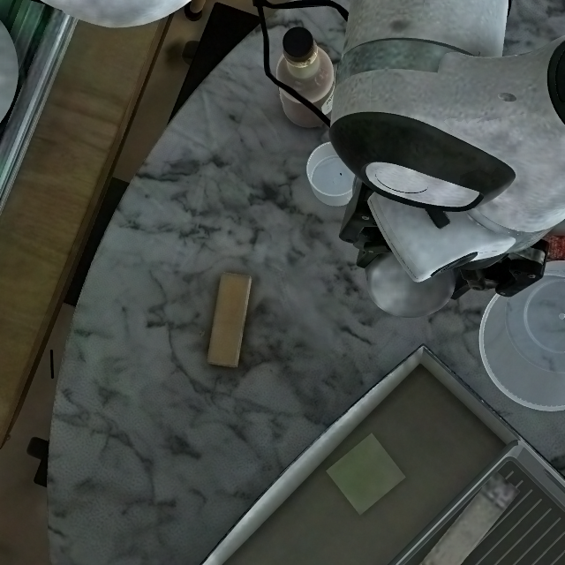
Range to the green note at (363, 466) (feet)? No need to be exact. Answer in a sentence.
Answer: The camera is separated from the green note at (363, 466) by 5 ft.
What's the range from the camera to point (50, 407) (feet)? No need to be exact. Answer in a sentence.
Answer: Point (50, 407) appears at a camera distance of 8 ft.
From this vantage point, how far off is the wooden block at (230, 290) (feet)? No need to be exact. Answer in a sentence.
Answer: The wooden block at (230, 290) appears at a camera distance of 5 ft.
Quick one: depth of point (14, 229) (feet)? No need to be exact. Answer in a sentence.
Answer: From the lens, point (14, 229) is about 5 ft away.
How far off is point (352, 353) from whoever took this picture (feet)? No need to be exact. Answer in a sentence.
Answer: From the viewpoint of this photo, point (352, 353) is 5 ft away.
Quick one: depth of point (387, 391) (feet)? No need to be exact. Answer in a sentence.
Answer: From where the picture was taken, point (387, 391) is about 5 ft away.
